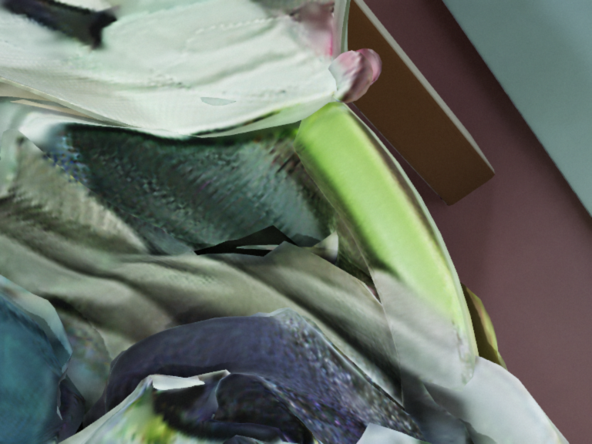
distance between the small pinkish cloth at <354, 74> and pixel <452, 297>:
112 millimeters
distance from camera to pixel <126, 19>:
798 millimeters
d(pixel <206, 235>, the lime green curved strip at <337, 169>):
65 millimeters
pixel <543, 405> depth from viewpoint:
1283 millimeters
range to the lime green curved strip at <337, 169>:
779 millimeters
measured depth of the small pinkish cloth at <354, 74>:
786 millimeters
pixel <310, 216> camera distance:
798 millimeters
